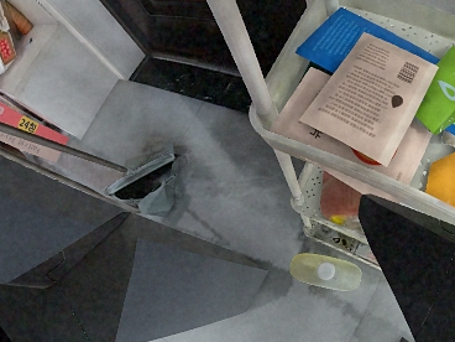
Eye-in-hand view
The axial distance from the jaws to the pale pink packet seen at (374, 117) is 13.1 cm.
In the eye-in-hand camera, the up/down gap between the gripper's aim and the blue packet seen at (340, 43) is 7.5 cm up.
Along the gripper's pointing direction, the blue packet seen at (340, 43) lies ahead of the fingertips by 21.3 cm.
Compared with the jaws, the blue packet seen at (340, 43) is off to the right.
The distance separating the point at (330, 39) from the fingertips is 25.9 cm.
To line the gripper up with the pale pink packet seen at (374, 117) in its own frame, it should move 11.8 cm right and 1.4 cm up.
